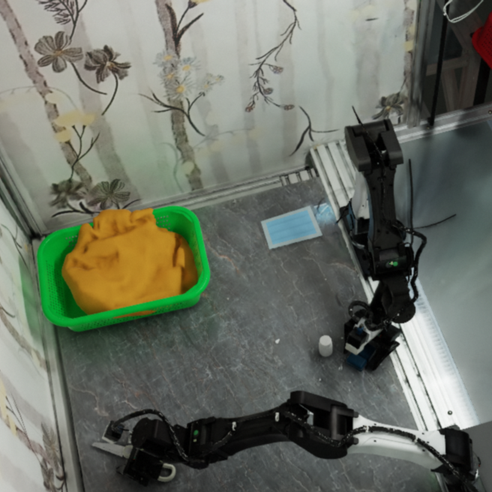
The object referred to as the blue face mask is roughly 0.4 feet long.
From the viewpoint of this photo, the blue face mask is 7.2 feet away.
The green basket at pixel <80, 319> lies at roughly 6.5 feet from the camera.
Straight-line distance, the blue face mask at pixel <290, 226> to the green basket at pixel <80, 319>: 1.8 feet.
